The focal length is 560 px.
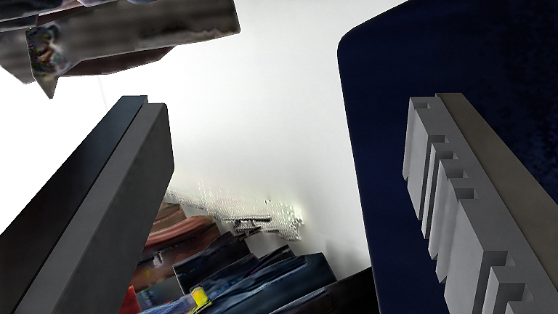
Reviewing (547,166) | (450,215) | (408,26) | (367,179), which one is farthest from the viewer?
(367,179)

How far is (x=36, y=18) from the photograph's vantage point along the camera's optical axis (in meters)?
1.57

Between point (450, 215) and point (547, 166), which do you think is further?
point (547, 166)

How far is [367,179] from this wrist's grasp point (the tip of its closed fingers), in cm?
24.1

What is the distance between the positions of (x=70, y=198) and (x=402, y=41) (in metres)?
0.26

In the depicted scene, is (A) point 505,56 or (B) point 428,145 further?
(A) point 505,56

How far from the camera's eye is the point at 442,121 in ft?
0.23

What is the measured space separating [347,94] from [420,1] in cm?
6.8

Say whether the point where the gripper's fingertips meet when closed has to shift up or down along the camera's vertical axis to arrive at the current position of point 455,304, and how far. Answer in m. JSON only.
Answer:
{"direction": "down", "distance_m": 0.017}

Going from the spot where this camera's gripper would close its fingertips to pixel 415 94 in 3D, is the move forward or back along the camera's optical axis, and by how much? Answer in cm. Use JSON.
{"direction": "forward", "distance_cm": 20.3}

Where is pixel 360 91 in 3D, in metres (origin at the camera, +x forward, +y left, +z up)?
(0.317, -0.046, 0.037)

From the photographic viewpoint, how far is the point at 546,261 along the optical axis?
0.04 meters

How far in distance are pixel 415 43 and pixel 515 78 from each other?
5.7 centimetres

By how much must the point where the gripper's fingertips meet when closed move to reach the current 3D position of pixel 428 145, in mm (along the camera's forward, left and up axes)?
(-14, -16, -2)

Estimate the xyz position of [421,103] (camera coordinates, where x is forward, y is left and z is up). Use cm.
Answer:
(7.5, -1.9, 0.7)

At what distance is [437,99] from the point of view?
2.98 inches

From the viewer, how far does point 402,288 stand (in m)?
0.30

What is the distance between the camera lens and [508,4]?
249 millimetres

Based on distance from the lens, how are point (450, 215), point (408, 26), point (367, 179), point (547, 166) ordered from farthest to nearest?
point (367, 179)
point (408, 26)
point (547, 166)
point (450, 215)

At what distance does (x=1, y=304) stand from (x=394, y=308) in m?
0.28

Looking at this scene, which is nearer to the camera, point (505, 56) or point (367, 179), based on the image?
point (505, 56)

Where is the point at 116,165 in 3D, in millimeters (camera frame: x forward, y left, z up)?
(62, 18, -1)

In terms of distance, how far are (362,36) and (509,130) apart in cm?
10.5

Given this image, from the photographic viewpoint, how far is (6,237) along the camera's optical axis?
0.05m

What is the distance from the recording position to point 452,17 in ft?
0.88

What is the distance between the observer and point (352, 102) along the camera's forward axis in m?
0.32
